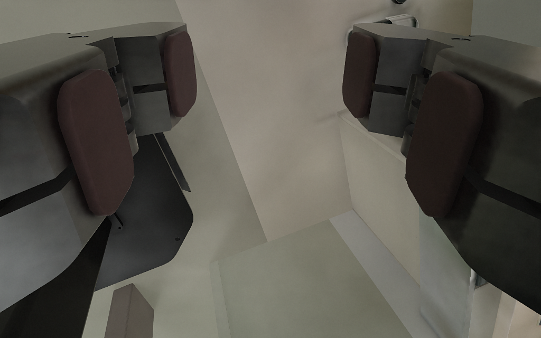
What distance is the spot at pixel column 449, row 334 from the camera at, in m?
0.80 meters
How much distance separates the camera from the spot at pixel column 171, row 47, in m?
0.11 meters
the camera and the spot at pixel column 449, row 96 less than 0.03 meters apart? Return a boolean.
false
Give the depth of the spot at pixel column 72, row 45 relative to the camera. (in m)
0.07 meters
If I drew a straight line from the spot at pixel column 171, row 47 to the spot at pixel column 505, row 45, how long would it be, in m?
0.10 meters
